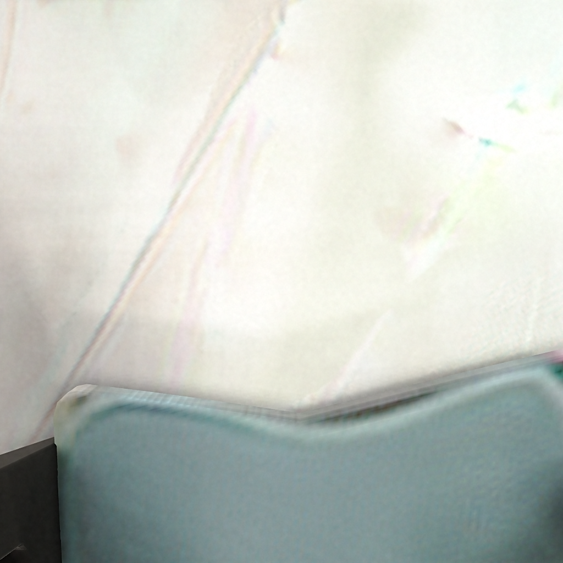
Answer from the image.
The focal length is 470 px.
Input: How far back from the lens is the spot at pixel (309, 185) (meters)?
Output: 0.067
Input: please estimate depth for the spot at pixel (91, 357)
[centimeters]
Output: 7.0
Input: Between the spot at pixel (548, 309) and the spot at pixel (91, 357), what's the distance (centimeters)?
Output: 6.8
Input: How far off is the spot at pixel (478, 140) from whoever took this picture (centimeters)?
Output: 6.6
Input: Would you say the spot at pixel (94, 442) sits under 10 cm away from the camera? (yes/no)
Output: yes
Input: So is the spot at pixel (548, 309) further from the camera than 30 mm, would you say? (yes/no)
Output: yes
